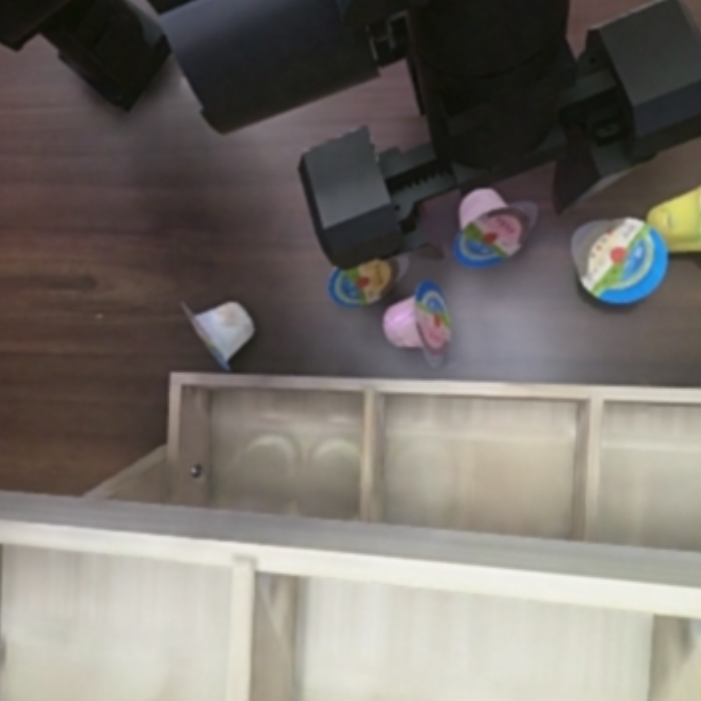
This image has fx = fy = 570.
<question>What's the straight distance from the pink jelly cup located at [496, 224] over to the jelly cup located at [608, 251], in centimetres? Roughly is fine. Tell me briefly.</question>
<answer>It's about 7 cm.</answer>
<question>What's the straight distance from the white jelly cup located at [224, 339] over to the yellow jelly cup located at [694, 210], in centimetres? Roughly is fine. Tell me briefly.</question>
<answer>It's about 30 cm.</answer>
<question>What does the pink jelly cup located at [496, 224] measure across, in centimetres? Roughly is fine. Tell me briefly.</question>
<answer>I'd put it at 4 cm.</answer>
